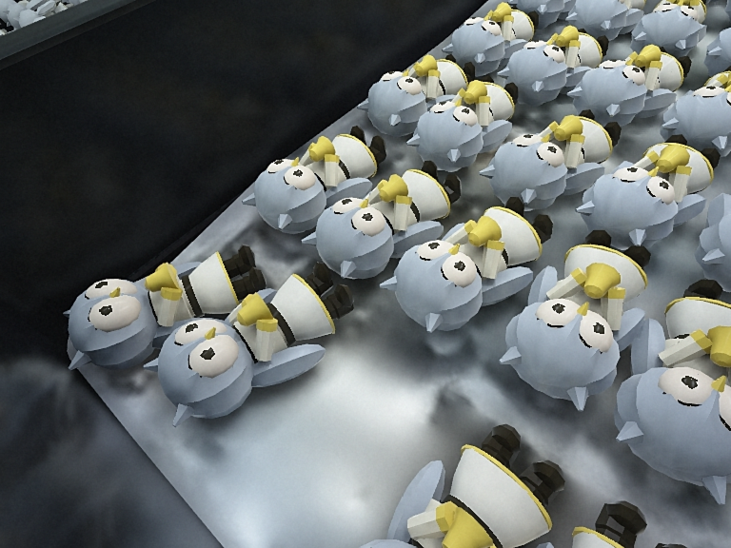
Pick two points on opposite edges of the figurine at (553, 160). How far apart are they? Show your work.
Physical size ≈ 2.7 cm
Edges: (540, 132), (570, 194)
Apparent size = √((570 − 540)² + (194 − 132)²) = 69 px
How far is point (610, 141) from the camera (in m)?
0.167
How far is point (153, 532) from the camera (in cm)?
8.2
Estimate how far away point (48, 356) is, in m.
0.127
